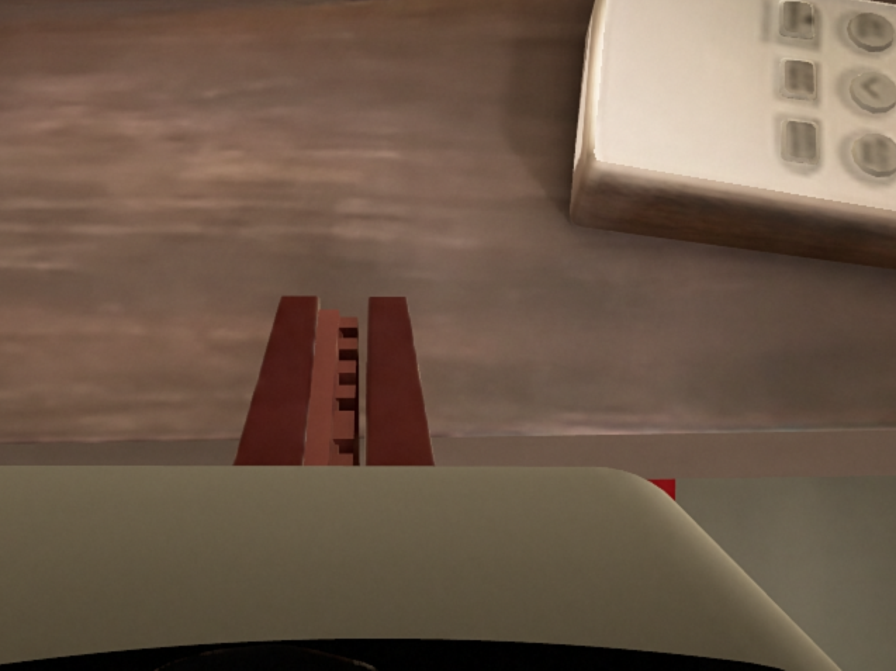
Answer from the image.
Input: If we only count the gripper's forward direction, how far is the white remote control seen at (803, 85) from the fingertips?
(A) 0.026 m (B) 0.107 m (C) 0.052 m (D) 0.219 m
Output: B
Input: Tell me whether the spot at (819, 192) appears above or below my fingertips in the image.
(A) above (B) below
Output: A
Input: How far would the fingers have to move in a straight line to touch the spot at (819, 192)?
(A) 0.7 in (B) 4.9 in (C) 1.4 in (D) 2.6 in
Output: B
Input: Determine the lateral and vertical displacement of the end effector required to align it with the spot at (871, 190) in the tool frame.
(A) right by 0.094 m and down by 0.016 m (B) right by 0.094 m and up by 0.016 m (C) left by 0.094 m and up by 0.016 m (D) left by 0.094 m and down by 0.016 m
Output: A
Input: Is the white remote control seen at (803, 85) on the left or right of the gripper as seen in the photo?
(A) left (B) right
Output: B
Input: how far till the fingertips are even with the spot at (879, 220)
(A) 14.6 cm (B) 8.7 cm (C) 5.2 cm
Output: B
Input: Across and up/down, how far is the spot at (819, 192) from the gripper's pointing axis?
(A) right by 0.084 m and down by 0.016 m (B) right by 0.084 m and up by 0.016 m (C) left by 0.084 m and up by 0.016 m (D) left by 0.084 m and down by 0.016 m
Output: A
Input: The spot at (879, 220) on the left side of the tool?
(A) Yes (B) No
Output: B
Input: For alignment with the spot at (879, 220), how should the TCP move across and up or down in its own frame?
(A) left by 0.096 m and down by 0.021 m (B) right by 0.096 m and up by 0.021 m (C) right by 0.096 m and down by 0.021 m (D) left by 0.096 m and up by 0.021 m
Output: C
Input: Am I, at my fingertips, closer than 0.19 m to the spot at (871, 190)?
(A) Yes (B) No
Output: A
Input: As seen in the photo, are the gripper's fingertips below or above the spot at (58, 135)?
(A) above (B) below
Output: B
